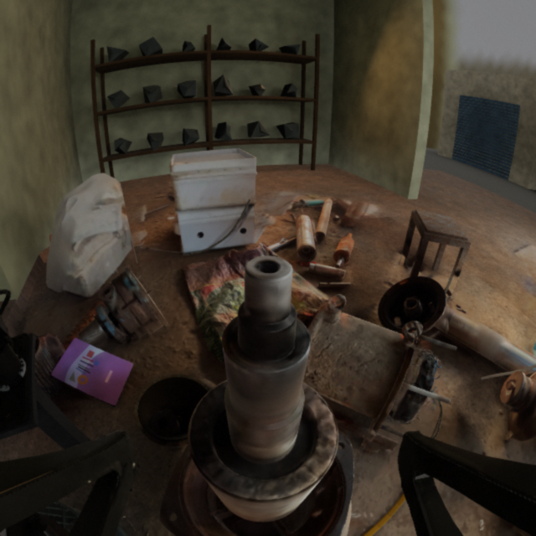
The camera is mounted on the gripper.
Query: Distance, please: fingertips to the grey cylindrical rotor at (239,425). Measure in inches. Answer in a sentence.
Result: The Euclidean distance from the gripper fingertips to the grey cylindrical rotor at (239,425) is 2.4 inches.
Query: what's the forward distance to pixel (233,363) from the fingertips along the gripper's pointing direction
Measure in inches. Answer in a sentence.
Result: Projected onto the approach axis, the distance from the fingertips to pixel (233,363) comes to 1.4 inches.
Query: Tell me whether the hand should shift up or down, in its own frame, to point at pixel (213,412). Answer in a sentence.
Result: For pointing at pixel (213,412), the required vertical shift in the gripper's own frame is down.
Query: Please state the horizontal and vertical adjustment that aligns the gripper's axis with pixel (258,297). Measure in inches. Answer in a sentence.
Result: To center pixel (258,297) on the tool axis, the gripper moves 0.1 inches left and 1.8 inches up.
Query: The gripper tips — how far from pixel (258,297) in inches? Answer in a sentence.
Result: Pixel (258,297) lies roughly 2.1 inches from the fingertips.
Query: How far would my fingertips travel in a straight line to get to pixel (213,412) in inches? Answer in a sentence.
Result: Pixel (213,412) lies roughly 4.6 inches from the fingertips.
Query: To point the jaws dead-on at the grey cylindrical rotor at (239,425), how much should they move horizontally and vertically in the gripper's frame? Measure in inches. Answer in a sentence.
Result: Aligning the claw with the grey cylindrical rotor at (239,425) in the gripper frame takes 0.5 inches left and 1.1 inches down.
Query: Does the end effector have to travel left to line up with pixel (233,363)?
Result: Yes
